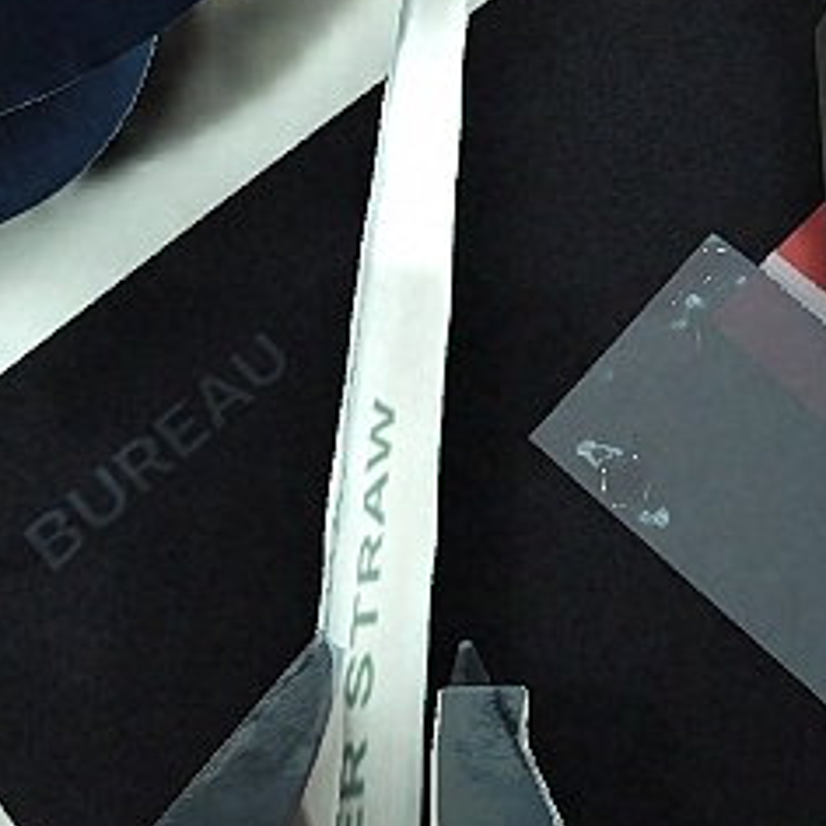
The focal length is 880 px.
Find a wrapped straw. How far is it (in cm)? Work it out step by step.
Position in the image: (400, 295)
Opposite edges: (343, 395), (444, 401)
Apparent size = sqrt((444 - 343)**2 + (401 - 395)**2) = 101 px
True size ~ 1.3 cm
Depth = focal length * true size / apparent size = 880 * 1.3 / 101 = 11.3 cm
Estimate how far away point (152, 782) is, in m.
0.112
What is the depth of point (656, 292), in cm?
14.1
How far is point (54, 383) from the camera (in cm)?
13.2
